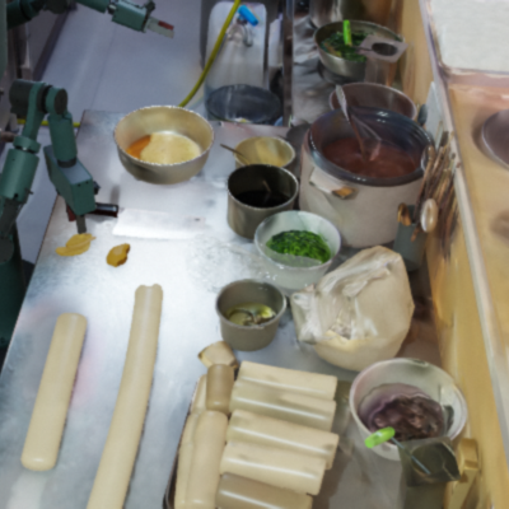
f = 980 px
Input: closer one? the short cream dough roll at (x=65, y=349) / the filled metal bowl at (x=176, y=157)
Answer in a sentence.
Output: The short cream dough roll at (x=65, y=349) and the filled metal bowl at (x=176, y=157) differ in depth, and the closer of them is the short cream dough roll.
Input: To grasp the short cream dough roll at (x=65, y=349), what opening width is needed? Answer in a sentence.
Output: The short cream dough roll at (x=65, y=349) is roughly 0.06 m across.
Input: How wide should I open the fingers to get around the filled metal bowl at (x=176, y=157)? Answer in a sentence.
Output: The filled metal bowl at (x=176, y=157) is roughly 0.21 m across.
